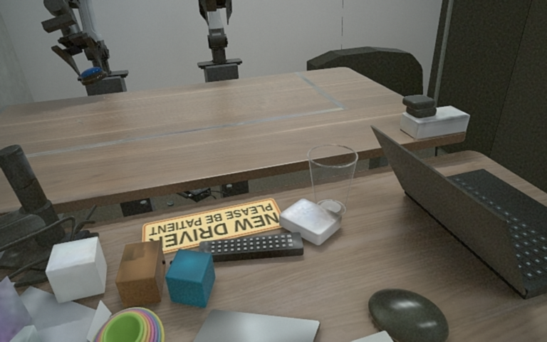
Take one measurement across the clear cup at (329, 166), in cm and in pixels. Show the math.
Real size ≈ 12.3 cm
Edge pixels: (320, 205), (335, 144)
Size in pixels = sqrt((335 - 320)^2 + (205 - 144)^2) = 63 px
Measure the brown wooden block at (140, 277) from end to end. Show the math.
Real size ≈ 9.7 cm
Edge pixels: (136, 243), (144, 304)
Size in pixels = sqrt((144 - 136)^2 + (304 - 243)^2) = 62 px
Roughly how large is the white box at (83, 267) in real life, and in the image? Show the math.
Real size ≈ 9.1 cm
Edge pixels: (47, 276), (106, 262)
Size in pixels = sqrt((106 - 47)^2 + (276 - 262)^2) = 61 px
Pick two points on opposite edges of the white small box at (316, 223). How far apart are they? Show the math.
Real size ≈ 10.0 cm
Edge pixels: (286, 208), (334, 232)
Size in pixels = sqrt((334 - 286)^2 + (232 - 208)^2) = 54 px
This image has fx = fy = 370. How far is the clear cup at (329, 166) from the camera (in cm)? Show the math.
Distance from the camera = focal length * real size / size in pixels = 370 * 12.3 / 63 = 72.2 cm
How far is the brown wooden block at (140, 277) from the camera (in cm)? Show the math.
Distance from the camera = focal length * real size / size in pixels = 370 * 9.7 / 62 = 57.9 cm
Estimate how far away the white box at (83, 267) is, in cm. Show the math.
Distance from the camera = focal length * real size / size in pixels = 370 * 9.1 / 61 = 55.2 cm
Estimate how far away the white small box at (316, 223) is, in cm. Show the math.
Distance from the camera = focal length * real size / size in pixels = 370 * 10.0 / 54 = 68.5 cm
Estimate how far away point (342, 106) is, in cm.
111.3
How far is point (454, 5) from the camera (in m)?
2.373
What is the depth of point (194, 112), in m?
1.125
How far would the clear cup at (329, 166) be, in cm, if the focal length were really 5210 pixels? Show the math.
Distance from the camera = focal length * real size / size in pixels = 5210 * 12.3 / 63 = 1017.2 cm
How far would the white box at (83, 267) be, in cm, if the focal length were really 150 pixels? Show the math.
Distance from the camera = focal length * real size / size in pixels = 150 * 9.1 / 61 = 22.4 cm
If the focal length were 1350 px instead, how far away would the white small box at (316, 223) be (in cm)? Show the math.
Distance from the camera = focal length * real size / size in pixels = 1350 * 10.0 / 54 = 250.0 cm
